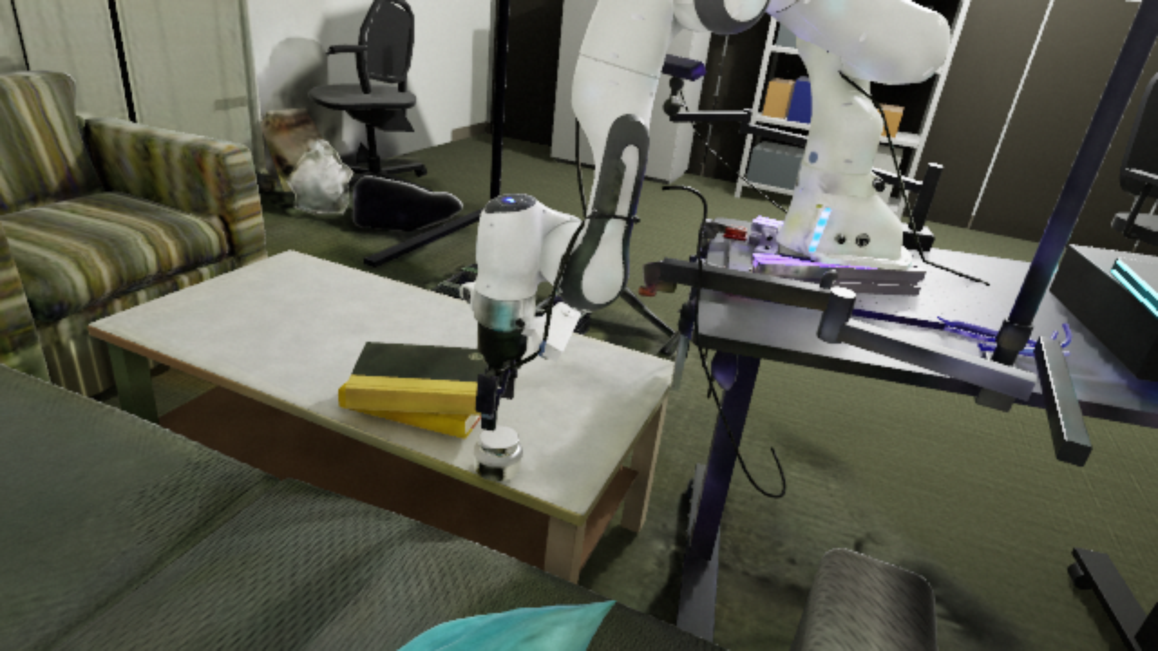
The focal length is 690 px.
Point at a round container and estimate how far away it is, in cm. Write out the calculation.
Location: (505, 463)
Endpoints: (474, 460), (520, 462)
Span in the image = sqrt((520 - 474)^2 + (462 - 460)^2) = 46 px
Actual span ≈ 7.3 cm
Distance from the camera = focal length * actual span / span in the image = 690 * 7.3 / 46 = 109.5 cm
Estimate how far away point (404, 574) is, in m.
0.93
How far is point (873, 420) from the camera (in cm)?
223.5
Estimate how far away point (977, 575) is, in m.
1.65
